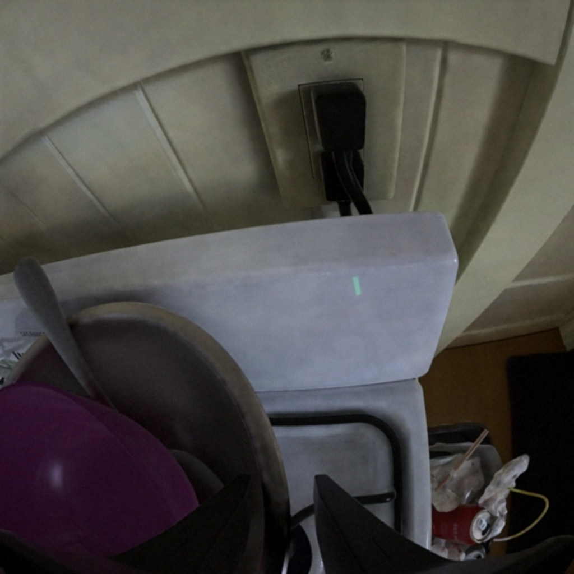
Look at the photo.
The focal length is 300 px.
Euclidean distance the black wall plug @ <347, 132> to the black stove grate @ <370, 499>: 199 mm
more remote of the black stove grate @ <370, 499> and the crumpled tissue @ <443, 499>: the crumpled tissue
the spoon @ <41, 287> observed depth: 122 mm
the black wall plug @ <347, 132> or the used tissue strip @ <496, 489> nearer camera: the black wall plug
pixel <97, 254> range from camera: 163 mm
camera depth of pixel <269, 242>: 144 mm
